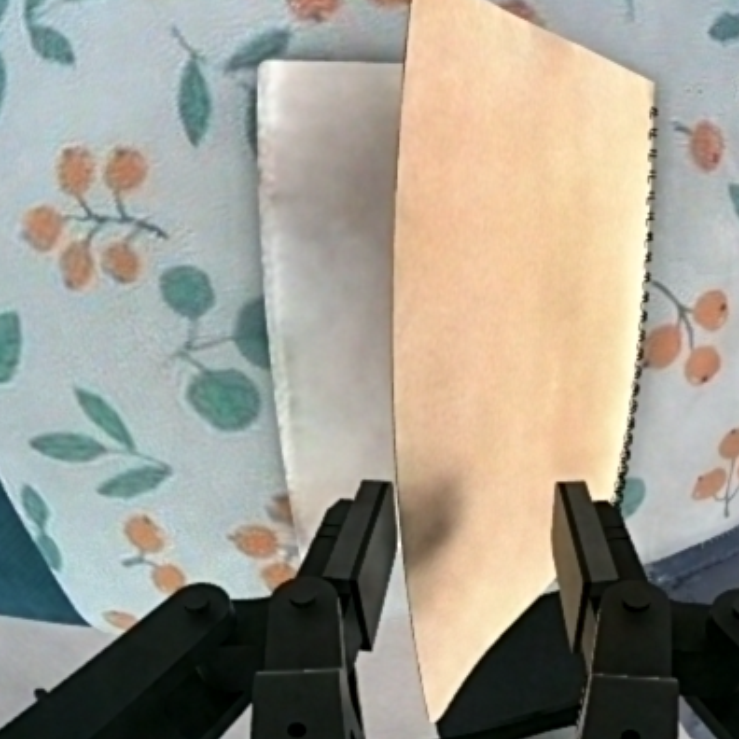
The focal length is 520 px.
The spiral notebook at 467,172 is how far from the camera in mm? 100
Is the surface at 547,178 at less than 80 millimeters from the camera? No.
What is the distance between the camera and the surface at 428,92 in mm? 83
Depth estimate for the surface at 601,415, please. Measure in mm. 181
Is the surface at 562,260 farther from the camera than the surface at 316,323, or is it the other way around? surface at 316,323
